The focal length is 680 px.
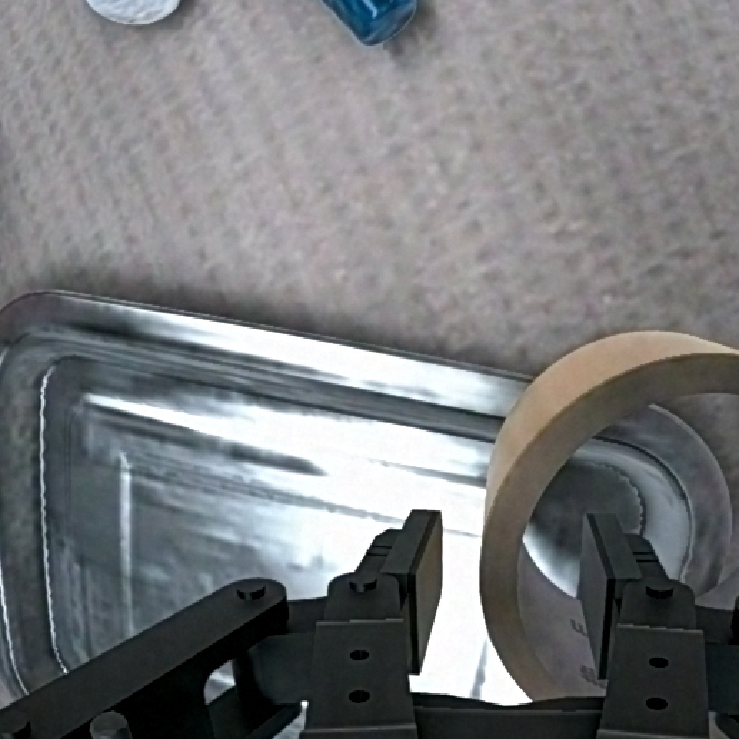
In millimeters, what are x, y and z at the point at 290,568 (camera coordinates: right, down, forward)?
(-28, 66, 220)

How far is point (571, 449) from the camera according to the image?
0.121 meters

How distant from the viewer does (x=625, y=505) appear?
19.3cm

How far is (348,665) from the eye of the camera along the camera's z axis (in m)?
0.078

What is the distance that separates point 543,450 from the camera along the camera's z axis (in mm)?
122

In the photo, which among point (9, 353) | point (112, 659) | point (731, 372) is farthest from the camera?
point (9, 353)

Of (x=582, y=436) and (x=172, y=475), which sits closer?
(x=582, y=436)

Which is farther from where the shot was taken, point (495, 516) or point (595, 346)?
point (595, 346)

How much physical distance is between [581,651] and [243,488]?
11.9 cm

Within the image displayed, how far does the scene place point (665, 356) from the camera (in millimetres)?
117

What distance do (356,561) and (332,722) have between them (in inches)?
5.91

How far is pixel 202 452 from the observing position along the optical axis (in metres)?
0.220

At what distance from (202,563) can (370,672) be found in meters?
0.166

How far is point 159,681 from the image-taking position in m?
0.083

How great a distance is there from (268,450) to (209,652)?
124 mm

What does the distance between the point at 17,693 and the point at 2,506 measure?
8.6 centimetres

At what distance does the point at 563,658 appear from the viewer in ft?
0.462

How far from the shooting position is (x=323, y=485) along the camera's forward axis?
0.212 meters

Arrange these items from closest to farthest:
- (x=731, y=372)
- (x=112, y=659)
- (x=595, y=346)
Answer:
(x=112, y=659) < (x=731, y=372) < (x=595, y=346)

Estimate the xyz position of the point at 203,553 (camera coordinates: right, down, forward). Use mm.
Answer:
(-60, 63, 227)

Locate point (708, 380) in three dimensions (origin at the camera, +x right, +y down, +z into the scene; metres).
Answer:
(0.062, 0.001, 0.114)

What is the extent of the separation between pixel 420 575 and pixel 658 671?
5.7 cm
